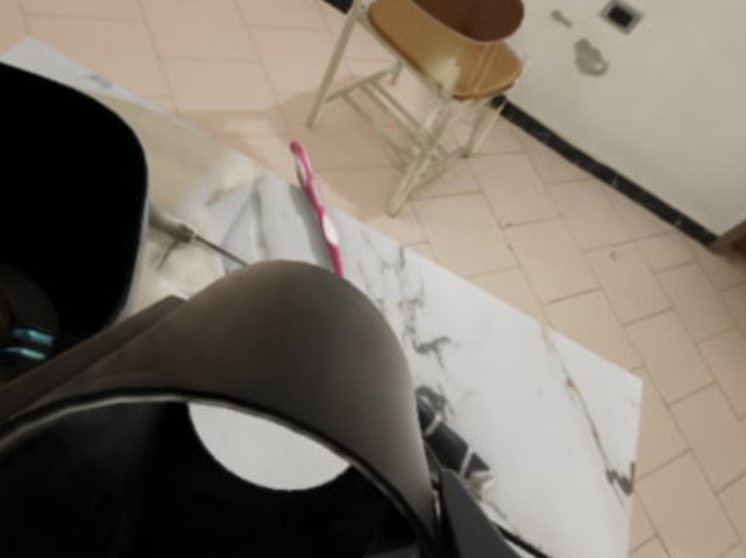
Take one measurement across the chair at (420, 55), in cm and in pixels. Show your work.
Actual span ≈ 54.1 cm
Edges: (341, 27), (513, 88)
Apparent span = sqrt((513 - 341)^2 + (88 - 27)^2) = 182 px
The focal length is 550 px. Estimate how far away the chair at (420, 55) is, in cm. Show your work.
Depth = focal length * actual span / apparent span = 550 * 54.1 / 182 = 163.5 cm
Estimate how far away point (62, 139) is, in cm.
28.5
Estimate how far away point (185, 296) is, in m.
0.383
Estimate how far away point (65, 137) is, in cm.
28.4
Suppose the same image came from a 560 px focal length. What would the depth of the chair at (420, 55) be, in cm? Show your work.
Depth = focal length * actual span / apparent span = 560 * 54.1 / 182 = 166.5 cm
